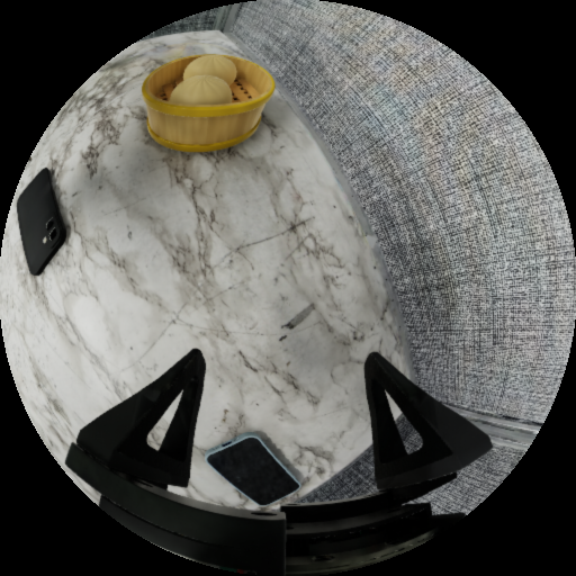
**Question:** Work out how far the light blue phone case seen at x=241, y=438 is from the camera's viewpoint.
**Answer:** 6.9 inches

**Question:** distance from the black phone seen at x=252, y=457 to the light blue phone case seen at x=241, y=438?
**Answer:** 1.4 inches

**Question:** Compared with the spot at pixel x=243, y=389, is the spot at pixel x=275, y=177 closer to the camera? True or false?
**Answer:** False

**Question:** How far into the scene is the black phone seen at x=252, y=457, counting from the camera?
**Answer:** 6.8 inches

**Question:** Say whether the spot at pixel x=340, y=294 sits closer to the lens than the spot at pixel x=231, y=249 does. True or false?
**Answer:** False

**Question:** How far from the camera would you say the spot at pixel x=206, y=246 is?
**Answer:** 7.3 inches

